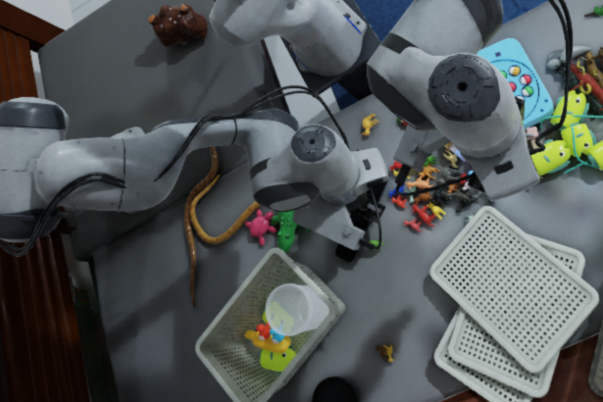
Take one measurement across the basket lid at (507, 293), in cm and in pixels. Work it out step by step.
True size ≈ 18.2 cm
Endpoints: (480, 325), (546, 249)
Apparent size = √((546 − 480)² + (325 − 249)²) = 101 px
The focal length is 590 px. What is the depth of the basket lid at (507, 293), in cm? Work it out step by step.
Depth = focal length × true size ÷ apparent size = 590 × 18.2 ÷ 101 = 106.3 cm
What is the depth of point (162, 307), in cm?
137.2
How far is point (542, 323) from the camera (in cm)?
103.5
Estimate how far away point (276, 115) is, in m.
1.032
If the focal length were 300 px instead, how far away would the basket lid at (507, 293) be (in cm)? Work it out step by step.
Depth = focal length × true size ÷ apparent size = 300 × 18.2 ÷ 101 = 54.1 cm
